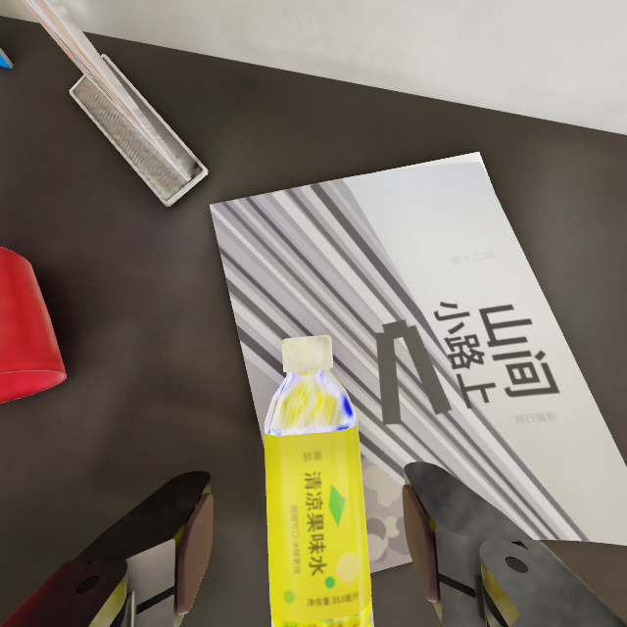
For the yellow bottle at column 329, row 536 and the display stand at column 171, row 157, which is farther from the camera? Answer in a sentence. For the yellow bottle at column 329, row 536 versus the display stand at column 171, row 157, the deeper object is the display stand.
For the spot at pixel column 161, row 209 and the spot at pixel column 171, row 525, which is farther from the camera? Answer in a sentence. For the spot at pixel column 161, row 209 versus the spot at pixel column 171, row 525, the deeper object is the spot at pixel column 161, row 209.
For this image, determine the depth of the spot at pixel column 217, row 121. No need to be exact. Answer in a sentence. Looking through the camera, the spot at pixel column 217, row 121 is about 9 in away.
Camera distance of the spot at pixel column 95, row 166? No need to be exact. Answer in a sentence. Relative to the camera, the spot at pixel column 95, row 166 sits at a depth of 8 in.
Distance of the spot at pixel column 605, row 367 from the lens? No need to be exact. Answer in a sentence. Judging by eye, the spot at pixel column 605, row 367 is 8 in from the camera.
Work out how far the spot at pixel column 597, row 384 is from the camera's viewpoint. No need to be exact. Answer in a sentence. The camera is separated from the spot at pixel column 597, row 384 by 7 in.
